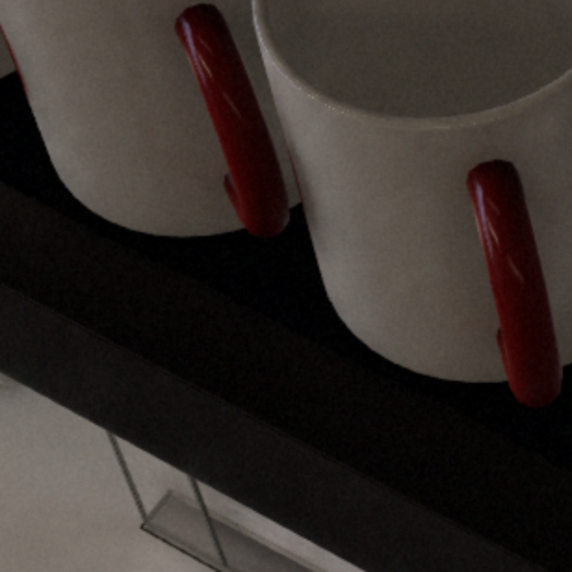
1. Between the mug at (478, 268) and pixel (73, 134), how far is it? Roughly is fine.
11 cm.
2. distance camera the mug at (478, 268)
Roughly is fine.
59 cm.
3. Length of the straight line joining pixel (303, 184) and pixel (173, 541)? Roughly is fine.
81 cm.
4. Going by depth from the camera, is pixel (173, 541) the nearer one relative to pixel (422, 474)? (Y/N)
N.
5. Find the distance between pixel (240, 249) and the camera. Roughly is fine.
67 cm.
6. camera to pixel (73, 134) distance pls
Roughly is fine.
65 cm.
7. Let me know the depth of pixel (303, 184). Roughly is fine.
61 cm.
